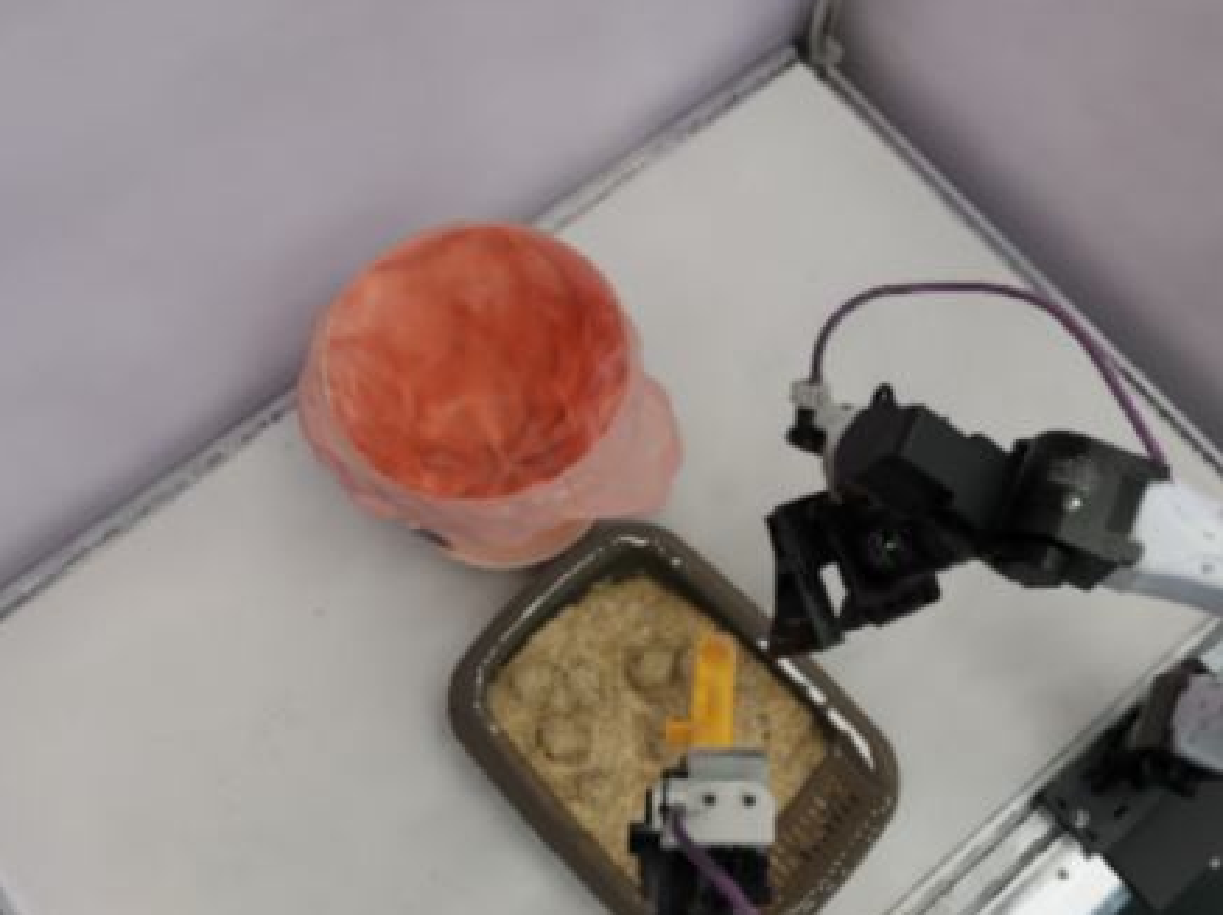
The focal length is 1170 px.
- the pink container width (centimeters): 26.7
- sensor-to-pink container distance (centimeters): 97.0
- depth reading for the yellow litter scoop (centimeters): 87.9
